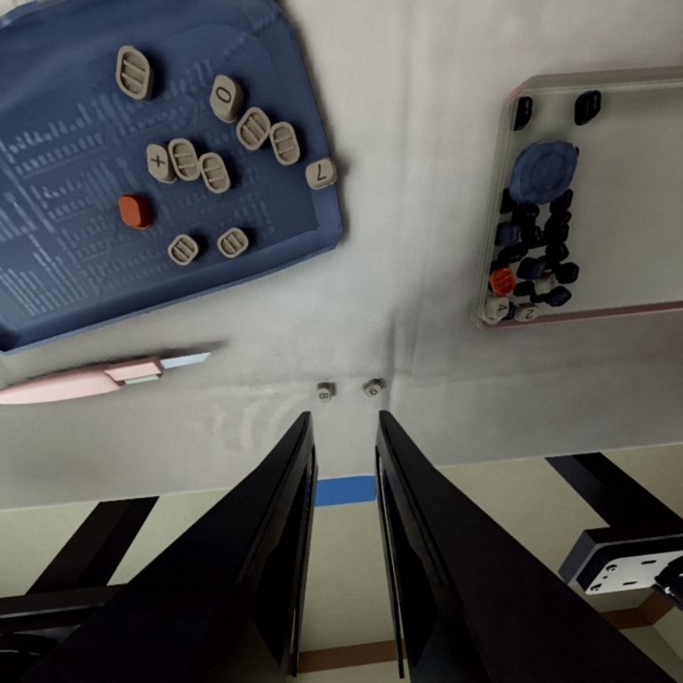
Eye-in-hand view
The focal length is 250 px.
Operator: What left-right shift would put the TCP in line with the beige button at pixel (319,172) (m)? Just the number. Count right as positive.
Robot: -0.009
Operator: What left-right shift would put the TCP in line with the orange button at pixel (129,204) (m)? Just the number. Count right as positive.
Robot: -0.076
Operator: What left-right shift would put the TCP in line with the small black key at pixel (589,106) (m)? Just the number. Count right as positive.
Robot: 0.085
Operator: What left-right shift would put the TCP in line with the spot at (633,570) (m)? Just the number. Use signs: + is right.
Robot: 0.280
Operator: What left-right shift would put the TCP in line with the spot at (49,573) (m)? Just the number. Use signs: + is right.
Robot: -0.292
Operator: What is the current distance between the fingertips and the spot at (344,370) (m)? Just the number.
Robot: 0.040
